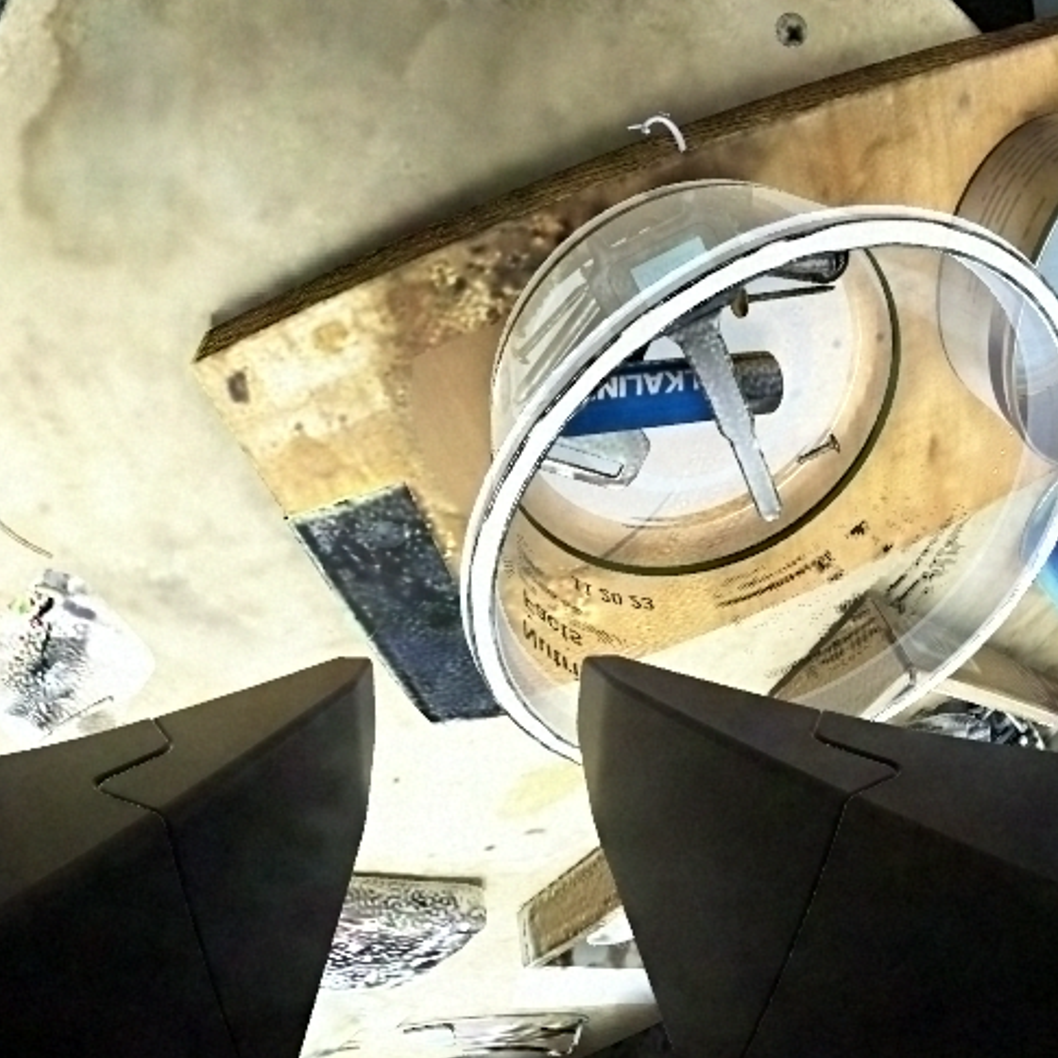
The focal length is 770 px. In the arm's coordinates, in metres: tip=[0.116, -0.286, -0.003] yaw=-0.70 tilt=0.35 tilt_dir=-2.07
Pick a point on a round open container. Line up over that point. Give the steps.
Round open container: at (1026, 179)
Going straight down, the gripper lands at: (435, 349)
Offset right in the picture ~ 0.129 m
Offset up in the picture ~ 0.051 m
Picture right, in the arm's axes = (cos(yaw), sin(yaw)) = (cos(-0.70), sin(-0.70)) = (0.765, -0.644)
Picture up, in the arm's axes = (-sin(yaw), cos(yaw)) = (0.644, 0.765)
Move = offset right * picture right + offset up * picture up = 0.129 * (0.765, -0.644) + 0.051 * (0.644, 0.765) = (0.132, -0.044) m
Target = tip + move = (0.116, -0.286) + (0.132, -0.044) = (0.248, -0.330) m
Length of the move = sqrt(0.132**2 + (-0.044)**2) = 0.139 m
Already lined up (within 0.02 m)? 0.139 >= 0.02, so no
